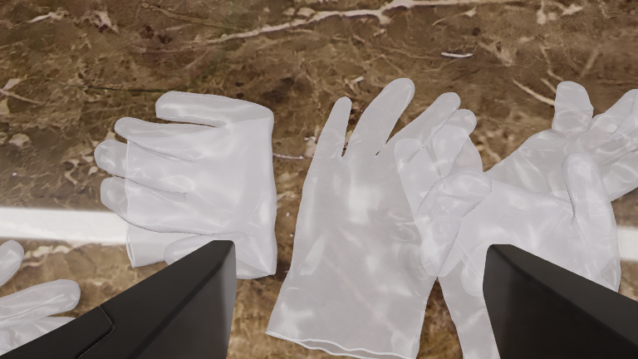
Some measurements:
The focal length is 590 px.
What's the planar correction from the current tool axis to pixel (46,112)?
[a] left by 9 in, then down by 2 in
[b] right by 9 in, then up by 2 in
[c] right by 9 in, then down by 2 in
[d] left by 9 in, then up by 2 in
a
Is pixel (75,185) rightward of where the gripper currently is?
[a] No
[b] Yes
a
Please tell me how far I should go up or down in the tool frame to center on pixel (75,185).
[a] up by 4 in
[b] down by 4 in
b
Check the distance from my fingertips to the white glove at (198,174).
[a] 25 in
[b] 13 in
b
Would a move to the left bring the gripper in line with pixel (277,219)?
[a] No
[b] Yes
b
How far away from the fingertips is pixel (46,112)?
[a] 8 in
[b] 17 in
b
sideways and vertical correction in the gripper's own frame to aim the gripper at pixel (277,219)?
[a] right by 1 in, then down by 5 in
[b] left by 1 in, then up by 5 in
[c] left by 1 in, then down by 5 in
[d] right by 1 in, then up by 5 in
c
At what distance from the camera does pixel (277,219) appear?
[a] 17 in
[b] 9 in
a
